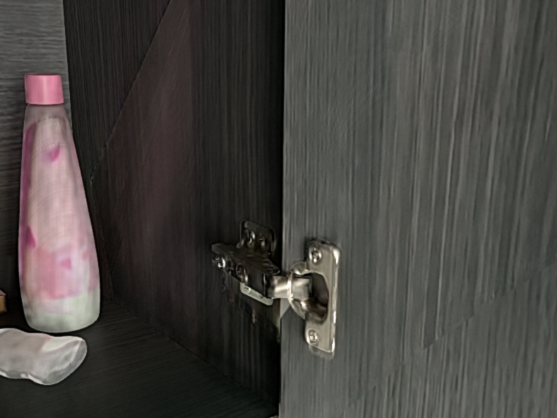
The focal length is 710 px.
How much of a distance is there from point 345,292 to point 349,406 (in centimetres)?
6.3

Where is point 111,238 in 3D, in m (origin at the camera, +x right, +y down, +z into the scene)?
(-0.136, 0.024, 0.591)

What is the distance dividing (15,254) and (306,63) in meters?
0.361

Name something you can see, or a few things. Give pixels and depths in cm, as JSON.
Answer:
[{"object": "white squeeze bottle", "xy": [38, 367], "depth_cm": 45.3}]

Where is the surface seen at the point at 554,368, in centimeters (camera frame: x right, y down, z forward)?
(11.3, 6.5, 28.1)

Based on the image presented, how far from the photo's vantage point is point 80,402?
0.444 m

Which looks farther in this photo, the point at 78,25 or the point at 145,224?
the point at 78,25

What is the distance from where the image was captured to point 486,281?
0.299 meters

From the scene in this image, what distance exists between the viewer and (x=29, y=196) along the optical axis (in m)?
0.524

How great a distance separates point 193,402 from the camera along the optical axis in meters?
0.445

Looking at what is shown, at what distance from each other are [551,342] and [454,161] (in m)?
0.085

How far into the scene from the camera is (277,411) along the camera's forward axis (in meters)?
0.434

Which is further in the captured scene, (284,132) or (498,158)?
(284,132)

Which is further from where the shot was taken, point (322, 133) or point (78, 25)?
point (78, 25)

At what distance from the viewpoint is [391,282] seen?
1.110ft

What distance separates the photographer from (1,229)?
60.0 cm

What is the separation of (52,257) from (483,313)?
338 millimetres

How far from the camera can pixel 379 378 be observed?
35.3 centimetres
